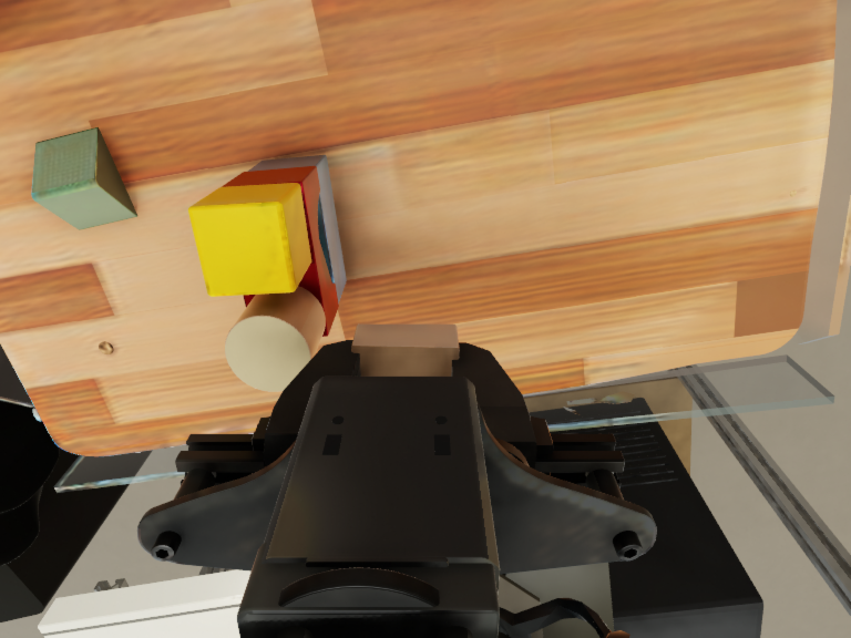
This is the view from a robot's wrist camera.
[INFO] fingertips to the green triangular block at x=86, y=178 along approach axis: 9.2 centimeters
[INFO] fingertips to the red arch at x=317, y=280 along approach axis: 5.0 centimeters
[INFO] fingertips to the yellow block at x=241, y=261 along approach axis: 2.1 centimeters
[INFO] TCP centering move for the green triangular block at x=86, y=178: Left: 13.4 centimeters and up: 3.7 centimeters
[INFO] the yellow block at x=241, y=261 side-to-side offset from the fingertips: Left: 5.2 centimeters
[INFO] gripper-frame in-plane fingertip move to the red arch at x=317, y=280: Left: 3.4 centimeters and up: 0.9 centimeters
